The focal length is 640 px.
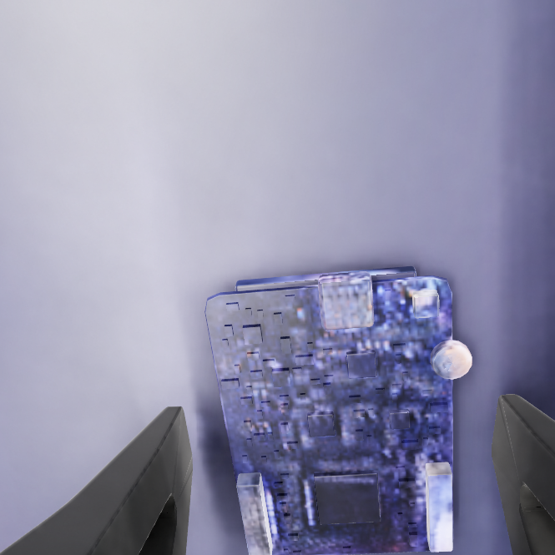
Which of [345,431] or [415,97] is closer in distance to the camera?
[415,97]

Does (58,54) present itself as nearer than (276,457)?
Yes

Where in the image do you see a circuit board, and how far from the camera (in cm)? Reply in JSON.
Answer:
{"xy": [305, 375], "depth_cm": 11.2}

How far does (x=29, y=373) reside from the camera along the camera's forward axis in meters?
0.121

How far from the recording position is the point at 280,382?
0.112 meters

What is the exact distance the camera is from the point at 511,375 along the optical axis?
0.379ft

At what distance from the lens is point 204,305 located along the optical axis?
11.3 centimetres

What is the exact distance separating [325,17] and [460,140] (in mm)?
28

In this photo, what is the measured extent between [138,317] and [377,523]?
61 millimetres

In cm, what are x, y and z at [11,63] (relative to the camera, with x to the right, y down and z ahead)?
(-4.0, -3.2, 9.8)

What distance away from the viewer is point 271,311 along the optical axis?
10.7 centimetres

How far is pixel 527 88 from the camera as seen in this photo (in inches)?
3.74

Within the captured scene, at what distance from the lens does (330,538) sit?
0.419 ft

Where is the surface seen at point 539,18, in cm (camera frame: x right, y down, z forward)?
(3.7, -3.7, 9.1)

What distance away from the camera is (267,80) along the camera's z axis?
97mm

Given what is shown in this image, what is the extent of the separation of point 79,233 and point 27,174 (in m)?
0.012

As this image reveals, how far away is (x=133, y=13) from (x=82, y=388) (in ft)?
0.222
